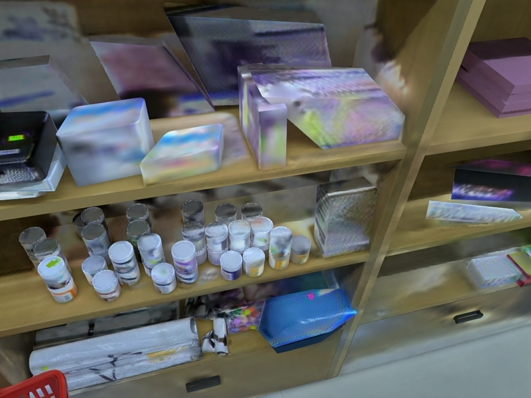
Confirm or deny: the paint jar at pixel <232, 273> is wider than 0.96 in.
yes

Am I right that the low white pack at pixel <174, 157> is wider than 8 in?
no

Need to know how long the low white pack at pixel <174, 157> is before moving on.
6.1 in

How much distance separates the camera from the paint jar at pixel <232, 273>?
38.8 in

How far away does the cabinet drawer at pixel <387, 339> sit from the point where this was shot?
59.8 in

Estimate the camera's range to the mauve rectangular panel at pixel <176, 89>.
33.1 in

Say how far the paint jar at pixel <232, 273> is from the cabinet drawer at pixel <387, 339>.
32.3 in

